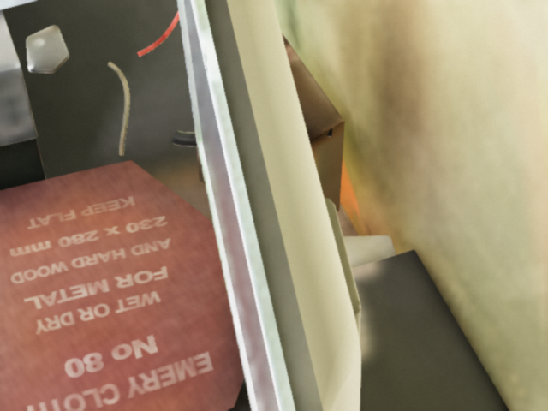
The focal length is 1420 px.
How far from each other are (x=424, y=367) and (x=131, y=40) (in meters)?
0.49

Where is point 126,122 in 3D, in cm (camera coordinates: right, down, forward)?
(-11.3, -6.4, 109.1)

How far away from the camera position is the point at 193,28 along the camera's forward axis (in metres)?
0.91

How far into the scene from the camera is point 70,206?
45.76 inches

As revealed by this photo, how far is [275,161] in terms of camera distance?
72.7 centimetres

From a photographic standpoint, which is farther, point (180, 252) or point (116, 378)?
point (180, 252)

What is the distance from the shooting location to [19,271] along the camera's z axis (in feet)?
3.70

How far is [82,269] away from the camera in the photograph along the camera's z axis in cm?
112.5

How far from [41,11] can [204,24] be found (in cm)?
71.2

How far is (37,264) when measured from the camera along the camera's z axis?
1.13 meters

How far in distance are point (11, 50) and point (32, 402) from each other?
262mm

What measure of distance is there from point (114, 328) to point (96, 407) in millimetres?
66

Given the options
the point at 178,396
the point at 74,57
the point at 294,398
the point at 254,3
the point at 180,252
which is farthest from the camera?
the point at 74,57

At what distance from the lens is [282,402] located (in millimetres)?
631

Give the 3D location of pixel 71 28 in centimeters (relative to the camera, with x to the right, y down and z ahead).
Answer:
(-20.1, -17.6, 141.6)

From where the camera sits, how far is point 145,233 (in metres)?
1.15

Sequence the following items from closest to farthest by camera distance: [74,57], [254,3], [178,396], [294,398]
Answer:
[294,398] < [254,3] < [178,396] < [74,57]

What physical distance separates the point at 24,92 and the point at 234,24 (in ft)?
1.18

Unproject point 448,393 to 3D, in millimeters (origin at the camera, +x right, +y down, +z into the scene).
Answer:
(133, 143, 1085)

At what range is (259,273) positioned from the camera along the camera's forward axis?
0.67 metres

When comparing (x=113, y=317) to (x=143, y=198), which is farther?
(x=143, y=198)

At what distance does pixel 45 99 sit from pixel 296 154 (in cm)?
64.8

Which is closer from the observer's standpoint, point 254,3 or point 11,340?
point 254,3
